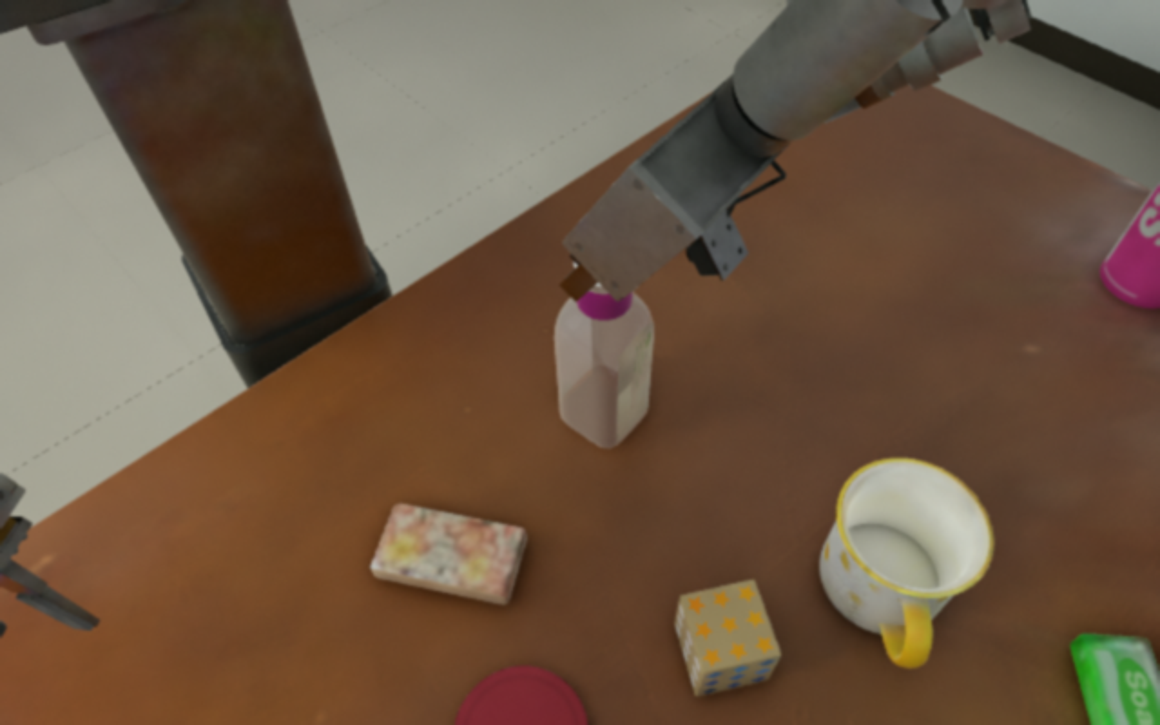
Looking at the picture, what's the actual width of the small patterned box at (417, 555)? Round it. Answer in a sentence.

The real width of the small patterned box at (417, 555) is roughly 0.06 metres.

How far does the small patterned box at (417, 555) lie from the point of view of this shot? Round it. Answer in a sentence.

The small patterned box at (417, 555) sits 0.63 metres from the camera.

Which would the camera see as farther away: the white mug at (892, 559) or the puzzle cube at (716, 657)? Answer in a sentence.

Of the pair the white mug at (892, 559) and the puzzle cube at (716, 657), the one farther out is the white mug.

